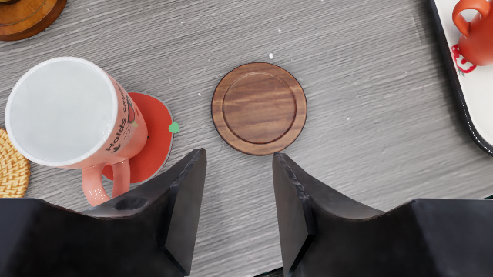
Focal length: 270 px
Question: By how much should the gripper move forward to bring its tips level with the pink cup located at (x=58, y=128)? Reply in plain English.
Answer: 48 mm from the fingertips.

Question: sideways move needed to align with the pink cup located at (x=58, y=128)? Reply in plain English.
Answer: 138 mm left, more or less.

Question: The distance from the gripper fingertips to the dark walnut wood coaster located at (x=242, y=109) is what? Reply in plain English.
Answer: My estimate: 117 mm.

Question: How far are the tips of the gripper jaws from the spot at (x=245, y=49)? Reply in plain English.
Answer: 161 mm.

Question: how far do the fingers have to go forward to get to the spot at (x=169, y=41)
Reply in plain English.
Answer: Roughly 160 mm.

